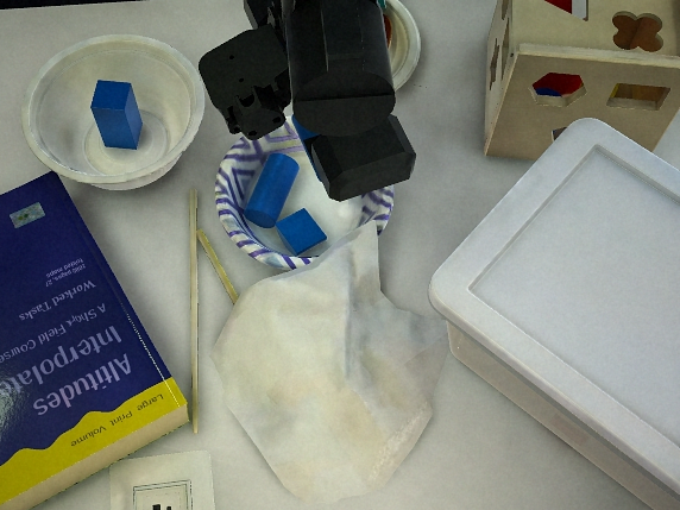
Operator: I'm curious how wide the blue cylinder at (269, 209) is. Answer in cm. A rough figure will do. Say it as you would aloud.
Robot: three centimetres
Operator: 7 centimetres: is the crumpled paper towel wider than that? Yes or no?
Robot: yes
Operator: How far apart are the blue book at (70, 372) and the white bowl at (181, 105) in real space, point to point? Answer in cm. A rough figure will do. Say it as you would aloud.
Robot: twenty-seven centimetres
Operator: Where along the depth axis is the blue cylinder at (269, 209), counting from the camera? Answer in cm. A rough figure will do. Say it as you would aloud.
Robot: seventy-four centimetres
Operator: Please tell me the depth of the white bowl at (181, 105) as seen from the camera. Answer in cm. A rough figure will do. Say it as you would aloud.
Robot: eighty centimetres
